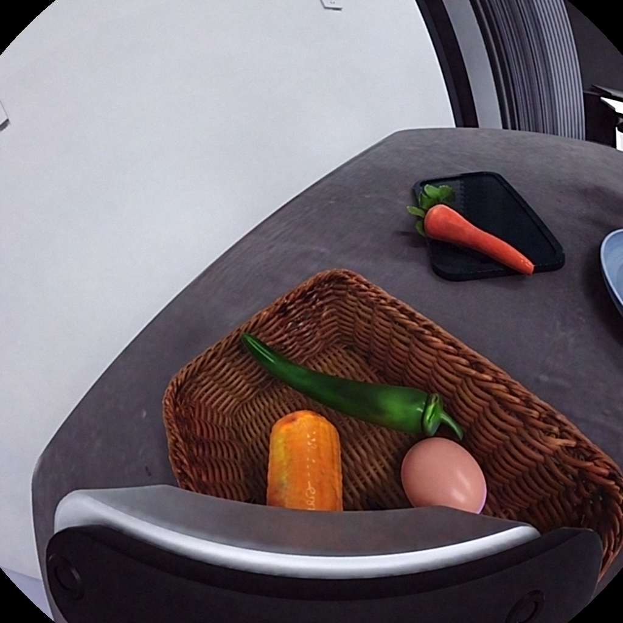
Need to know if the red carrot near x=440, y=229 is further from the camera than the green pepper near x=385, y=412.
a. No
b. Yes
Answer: b
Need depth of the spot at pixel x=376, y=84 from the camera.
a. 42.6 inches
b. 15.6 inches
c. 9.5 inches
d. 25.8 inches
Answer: d
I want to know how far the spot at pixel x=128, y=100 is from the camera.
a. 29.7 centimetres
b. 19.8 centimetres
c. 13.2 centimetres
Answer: a
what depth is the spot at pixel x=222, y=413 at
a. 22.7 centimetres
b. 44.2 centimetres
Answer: a
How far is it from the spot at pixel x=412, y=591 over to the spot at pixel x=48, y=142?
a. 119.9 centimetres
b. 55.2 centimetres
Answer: b
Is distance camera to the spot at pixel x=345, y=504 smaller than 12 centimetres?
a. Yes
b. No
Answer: b
